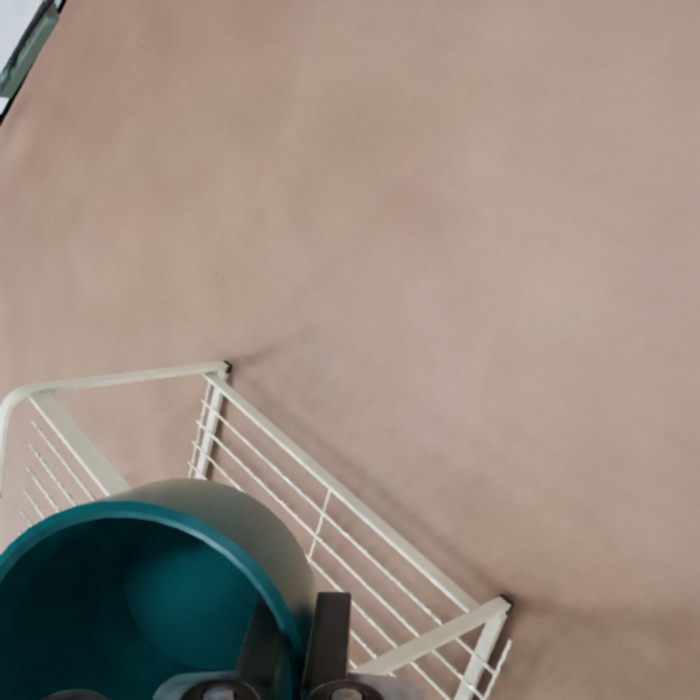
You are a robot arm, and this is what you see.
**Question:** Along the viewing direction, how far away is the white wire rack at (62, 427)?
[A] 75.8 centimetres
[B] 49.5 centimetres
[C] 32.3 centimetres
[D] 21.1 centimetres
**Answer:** B

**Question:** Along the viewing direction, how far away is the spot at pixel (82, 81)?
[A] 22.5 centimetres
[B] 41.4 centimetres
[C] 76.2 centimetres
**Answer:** C

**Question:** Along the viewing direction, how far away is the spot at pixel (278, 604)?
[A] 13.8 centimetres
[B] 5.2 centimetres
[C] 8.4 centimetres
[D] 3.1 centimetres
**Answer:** A

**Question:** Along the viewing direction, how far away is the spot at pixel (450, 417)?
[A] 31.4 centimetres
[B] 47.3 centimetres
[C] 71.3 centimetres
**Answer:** B

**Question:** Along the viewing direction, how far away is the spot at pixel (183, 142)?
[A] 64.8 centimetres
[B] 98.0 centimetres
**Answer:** A

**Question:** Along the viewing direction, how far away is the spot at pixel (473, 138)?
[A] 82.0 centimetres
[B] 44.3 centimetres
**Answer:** B

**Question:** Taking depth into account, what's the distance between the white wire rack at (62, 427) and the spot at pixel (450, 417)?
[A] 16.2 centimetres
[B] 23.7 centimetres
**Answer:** B

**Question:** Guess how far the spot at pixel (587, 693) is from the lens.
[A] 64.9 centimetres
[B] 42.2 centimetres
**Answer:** B

